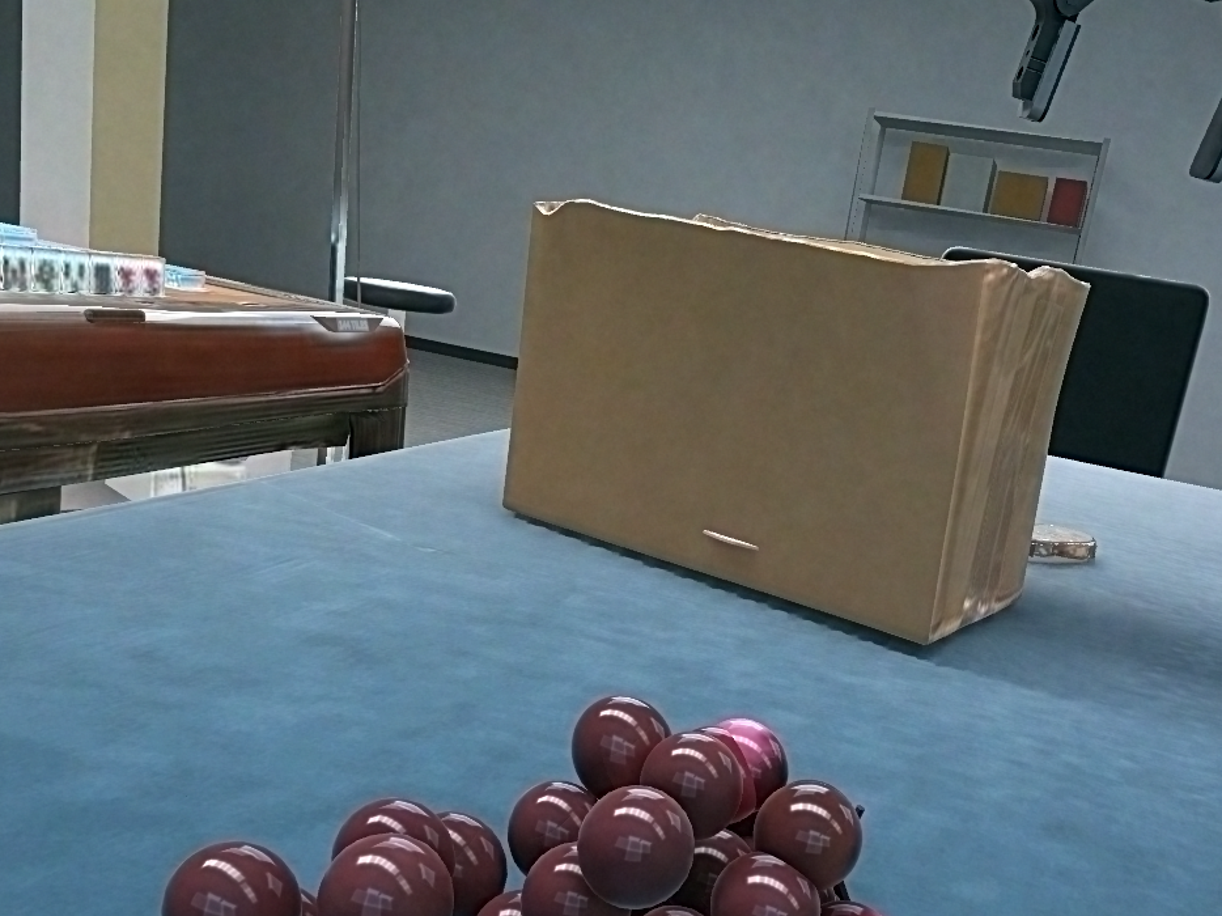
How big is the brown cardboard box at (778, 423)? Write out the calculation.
True span ≈ 25.5 cm
Edge pixels: (515, 384), (1045, 464)
Span in pixels = √((1045 - 515)² + (464 - 384)²) = 536 px
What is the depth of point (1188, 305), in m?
1.70
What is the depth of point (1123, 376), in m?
1.75
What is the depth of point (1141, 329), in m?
1.73
